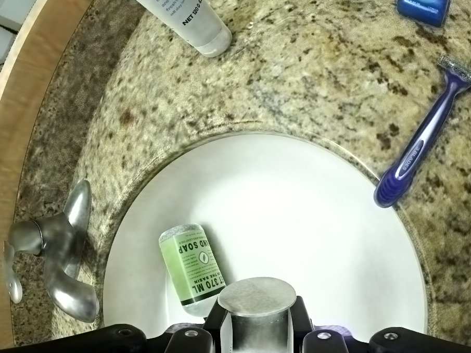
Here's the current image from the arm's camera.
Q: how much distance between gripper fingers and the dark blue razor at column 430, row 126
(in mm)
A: It's 146 mm.
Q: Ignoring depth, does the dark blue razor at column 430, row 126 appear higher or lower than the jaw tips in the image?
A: In the image, the dark blue razor at column 430, row 126 appears higher than the jaw tips.
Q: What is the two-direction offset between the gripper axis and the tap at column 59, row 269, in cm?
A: The alignment correction needed for the tap at column 59, row 269 in the gripper's frame is 19.5 cm to the left and 2.0 cm down.
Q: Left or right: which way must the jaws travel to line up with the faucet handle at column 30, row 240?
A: Left, no doubt.
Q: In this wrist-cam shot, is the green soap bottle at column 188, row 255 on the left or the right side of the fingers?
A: Left, as far as I can tell.
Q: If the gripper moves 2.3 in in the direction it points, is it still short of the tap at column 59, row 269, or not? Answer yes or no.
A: Yes
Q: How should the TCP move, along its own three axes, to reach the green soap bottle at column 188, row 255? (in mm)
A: Go 96 mm to the left, 16 mm down and 213 mm forward.
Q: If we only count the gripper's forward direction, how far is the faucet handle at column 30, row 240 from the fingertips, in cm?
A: Roughly 9.9 cm.
